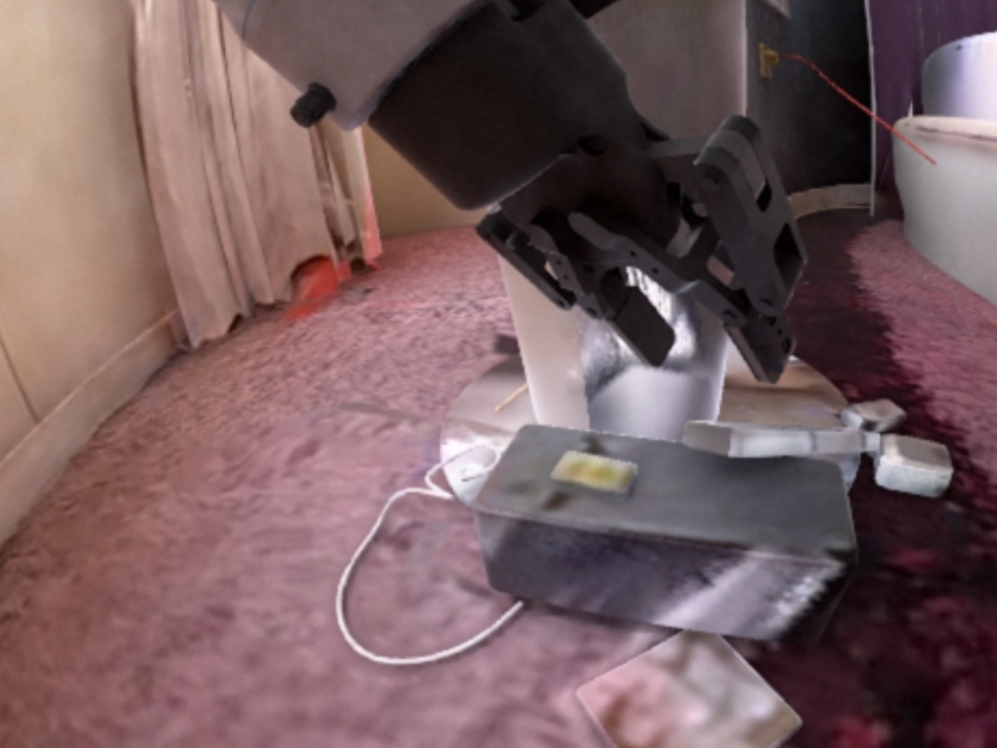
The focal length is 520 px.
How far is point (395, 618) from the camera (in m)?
0.30
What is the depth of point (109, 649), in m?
0.27
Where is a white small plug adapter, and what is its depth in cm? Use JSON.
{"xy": [922, 475], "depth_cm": 32.0}
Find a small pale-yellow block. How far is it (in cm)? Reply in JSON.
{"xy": [618, 478], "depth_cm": 26.6}
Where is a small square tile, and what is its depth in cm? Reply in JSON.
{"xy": [722, 712], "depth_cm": 21.6}
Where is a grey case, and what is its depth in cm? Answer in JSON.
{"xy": [594, 547], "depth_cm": 24.7}
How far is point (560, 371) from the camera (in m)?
0.38
